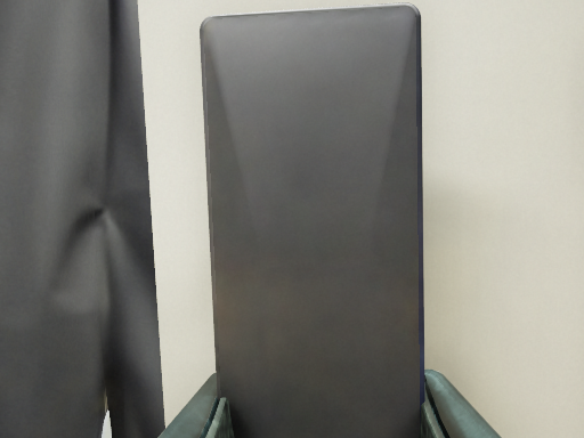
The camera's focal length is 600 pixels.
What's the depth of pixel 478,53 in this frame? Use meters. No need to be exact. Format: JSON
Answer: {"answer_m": 0.11}
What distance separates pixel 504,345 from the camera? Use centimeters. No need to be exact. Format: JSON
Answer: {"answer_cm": 11}
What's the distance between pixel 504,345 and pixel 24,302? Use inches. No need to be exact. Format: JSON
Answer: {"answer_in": 37}
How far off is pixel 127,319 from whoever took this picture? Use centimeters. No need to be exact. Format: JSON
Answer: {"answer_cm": 102}
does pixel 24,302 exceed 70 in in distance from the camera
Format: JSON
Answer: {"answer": false}
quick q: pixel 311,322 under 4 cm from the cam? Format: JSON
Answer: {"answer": false}
